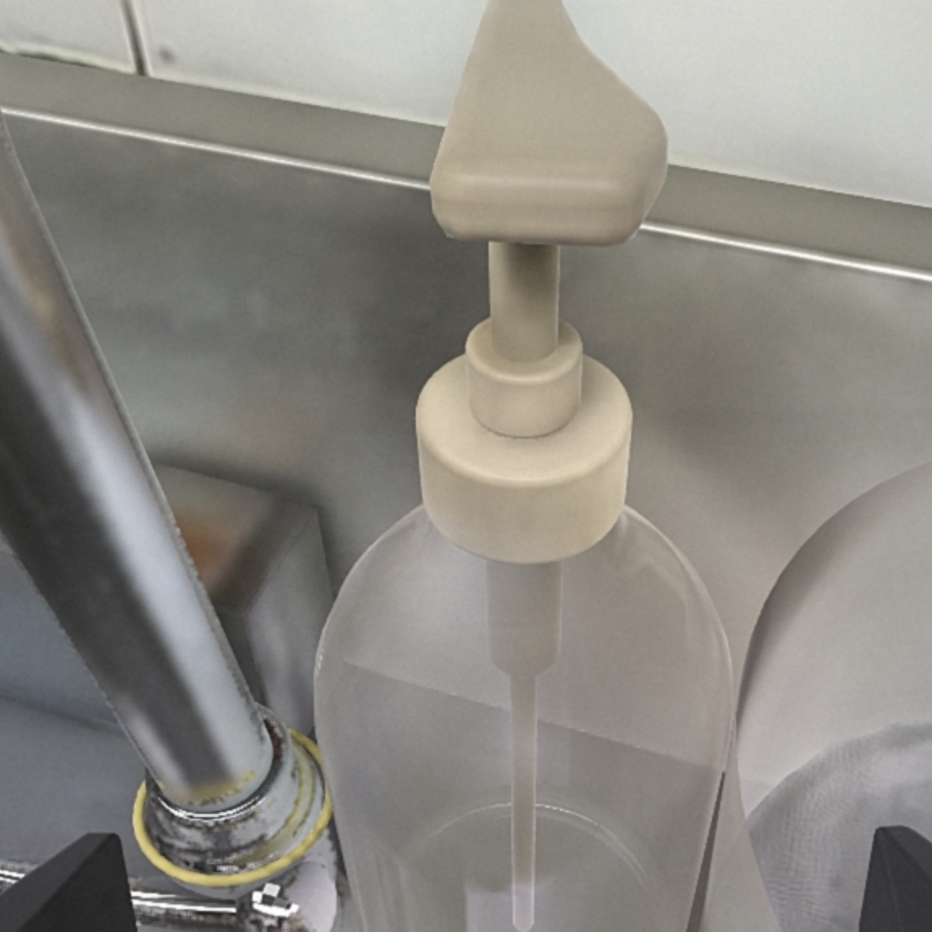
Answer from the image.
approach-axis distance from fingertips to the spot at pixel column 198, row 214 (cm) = 16.3
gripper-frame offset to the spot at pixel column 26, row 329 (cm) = 5.3 to the left, 4.0 up, 4.4 forward
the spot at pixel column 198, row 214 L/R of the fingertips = left
